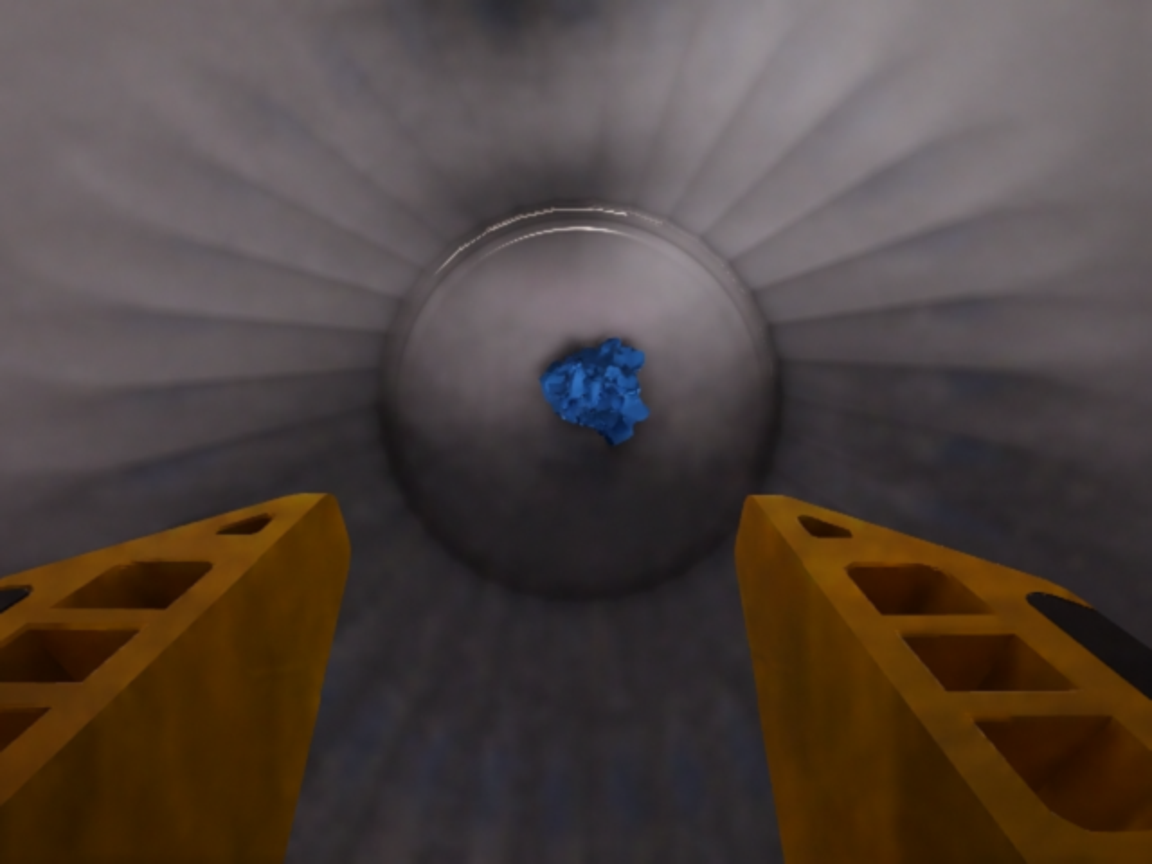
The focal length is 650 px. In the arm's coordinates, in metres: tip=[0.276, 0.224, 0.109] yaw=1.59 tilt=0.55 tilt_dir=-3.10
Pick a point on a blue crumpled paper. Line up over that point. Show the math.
Blue crumpled paper: at (584, 384)
Going straight down, the gripper lands at: (569, 402)
Gap right in the picture ≈ 0.007 m
Gap up in the picture ≈ 0.009 m
Picture right, in the arm's axes = (cos(yaw), sin(yaw)) = (cos(1.59), sin(1.59)) = (-0.019, 1.000)
Picture up, in the arm's axes = (-sin(yaw), cos(yaw)) = (-1.000, -0.019)
Move = gap right × picture right + gap up × picture up = 0.007 × (-0.019, 1.000) + 0.009 × (-1.000, -0.019) = (-0.009, 0.007) m
Target = tip + move = (0.276, 0.224) + (-0.009, 0.007) = (0.267, 0.231) m
Distance to move = √((-0.009)² + 0.007²) = 0.011 m
Lined up to begin with (within 0.02 m)? 0.011 < 0.02, so yes
